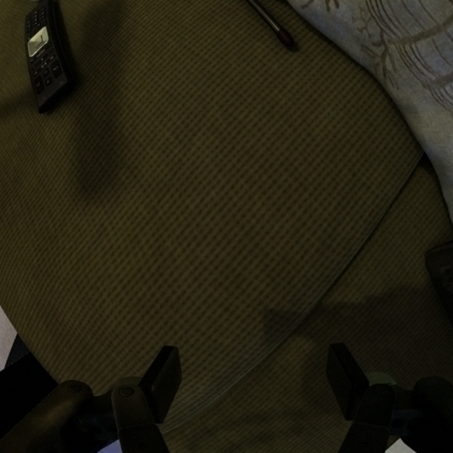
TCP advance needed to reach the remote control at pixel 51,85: 8.2cm
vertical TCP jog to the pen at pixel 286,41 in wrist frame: 22.4cm up
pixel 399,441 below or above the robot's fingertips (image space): Below
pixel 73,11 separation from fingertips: 41.7cm
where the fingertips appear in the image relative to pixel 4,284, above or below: Below
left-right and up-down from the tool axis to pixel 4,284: 28.7cm to the left; 1.2cm down
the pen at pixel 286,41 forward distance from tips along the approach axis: 7.9cm
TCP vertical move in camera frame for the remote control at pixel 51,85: Up
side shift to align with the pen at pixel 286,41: 3.0cm to the right
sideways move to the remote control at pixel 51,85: 21.5cm to the left
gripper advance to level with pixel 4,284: 7.9cm
